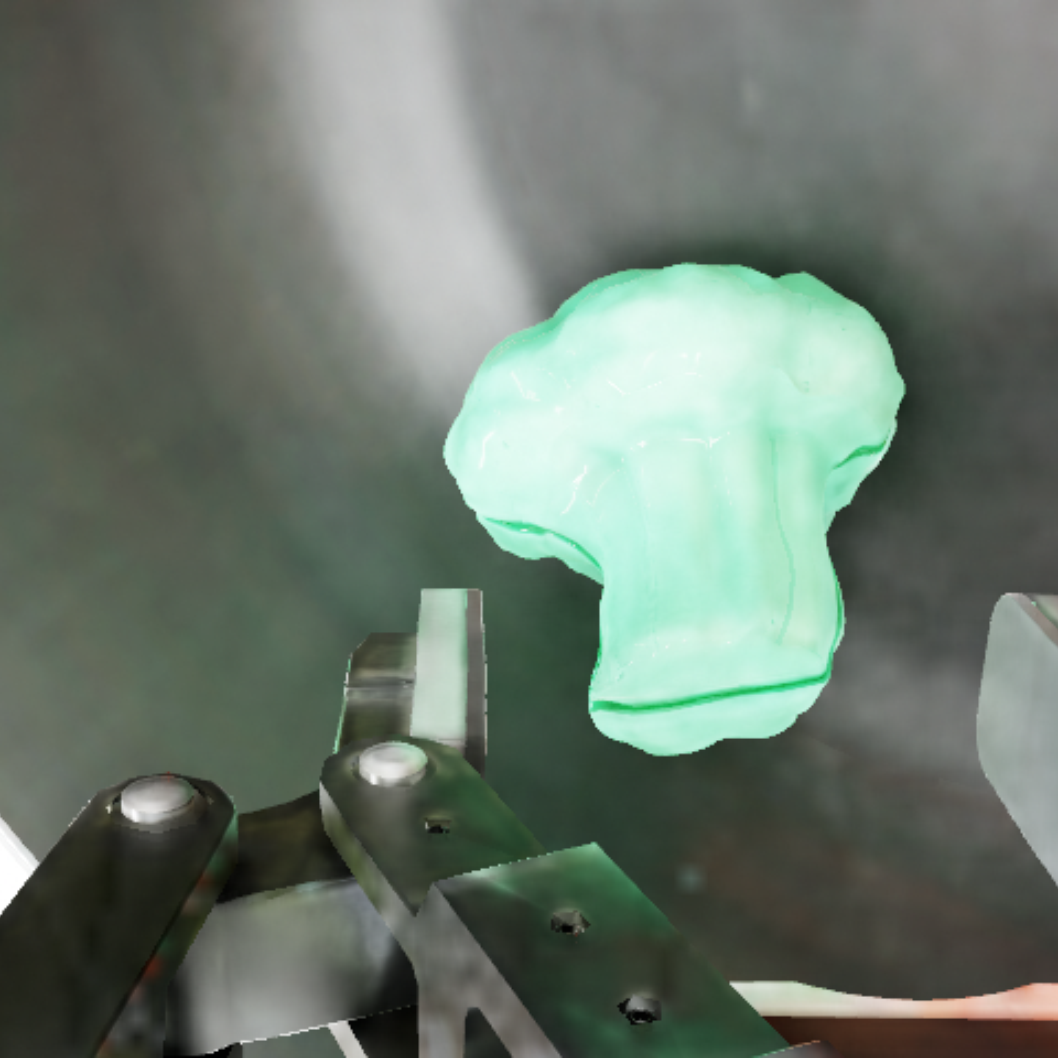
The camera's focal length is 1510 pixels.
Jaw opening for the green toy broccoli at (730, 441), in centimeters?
About 4.8 centimeters
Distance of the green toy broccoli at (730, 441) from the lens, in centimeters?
About 17.6 centimeters
